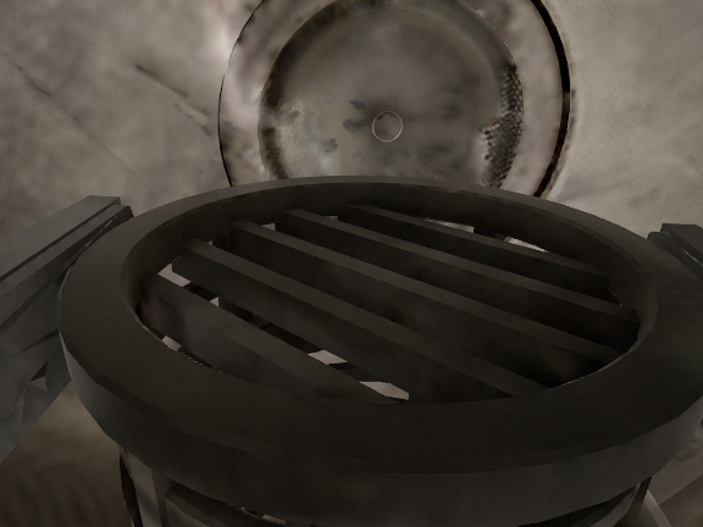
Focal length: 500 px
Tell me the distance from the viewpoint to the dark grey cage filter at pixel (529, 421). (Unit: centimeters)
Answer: I'd estimate 3.2 cm.
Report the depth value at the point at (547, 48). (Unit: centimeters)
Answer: Looks like 15.4 cm.
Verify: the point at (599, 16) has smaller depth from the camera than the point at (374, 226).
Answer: No.
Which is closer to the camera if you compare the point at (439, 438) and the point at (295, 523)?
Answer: The point at (439, 438), by the look of it.
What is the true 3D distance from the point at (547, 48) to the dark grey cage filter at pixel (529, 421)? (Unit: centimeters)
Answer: I get 15.2 cm.
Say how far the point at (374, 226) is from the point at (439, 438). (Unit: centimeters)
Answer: They're about 5.7 cm apart.
